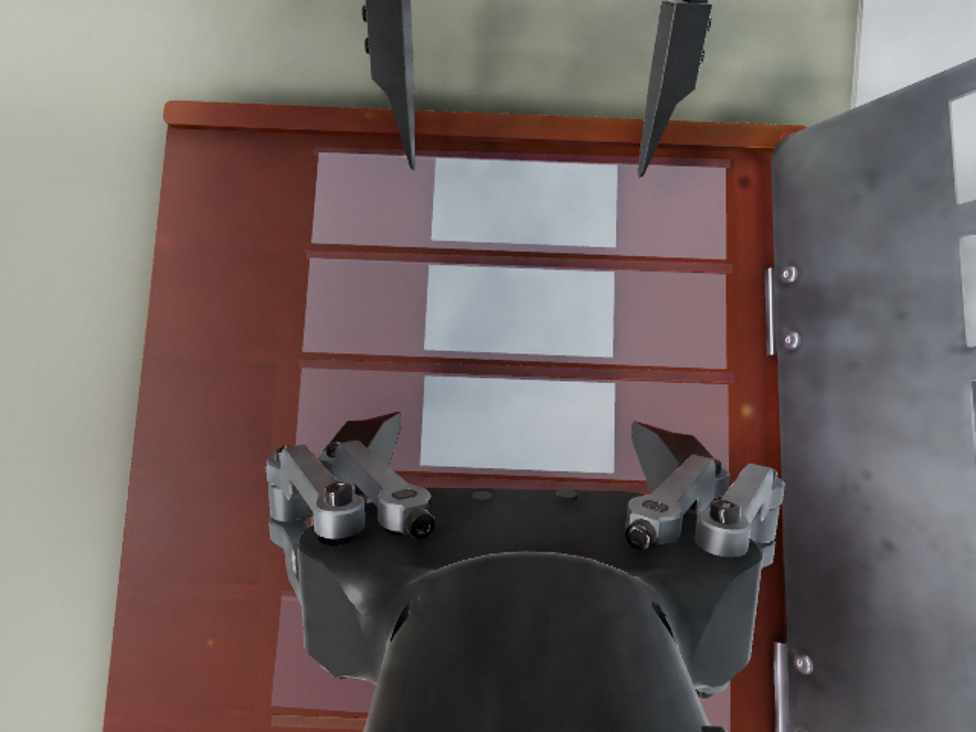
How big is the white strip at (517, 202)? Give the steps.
True size ≈ 7.6 cm
Edge pixels: (433, 199), (616, 206)
Apparent size = √((616 - 433)² + (206 - 199)²) = 183 px
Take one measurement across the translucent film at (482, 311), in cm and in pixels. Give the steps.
True size ≈ 17.1 cm
Edge pixels: (306, 305), (725, 321)
Apparent size = √((725 - 306)² + (321 - 305)²) = 419 px
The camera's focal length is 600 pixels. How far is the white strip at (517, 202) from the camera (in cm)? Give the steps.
Depth = focal length × true size / apparent size = 600 × 7.6 / 183 = 24.9 cm
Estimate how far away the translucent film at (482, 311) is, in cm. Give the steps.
Depth = focal length × true size / apparent size = 600 × 17.1 / 419 = 24.5 cm
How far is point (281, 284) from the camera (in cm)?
24.7
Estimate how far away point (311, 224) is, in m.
0.250
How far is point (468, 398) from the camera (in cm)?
23.8
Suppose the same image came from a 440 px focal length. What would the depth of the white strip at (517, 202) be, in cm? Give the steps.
Depth = focal length × true size / apparent size = 440 × 7.6 / 183 = 18.3 cm
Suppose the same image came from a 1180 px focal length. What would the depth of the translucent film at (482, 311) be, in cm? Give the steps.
Depth = focal length × true size / apparent size = 1180 × 17.1 / 419 = 48.2 cm
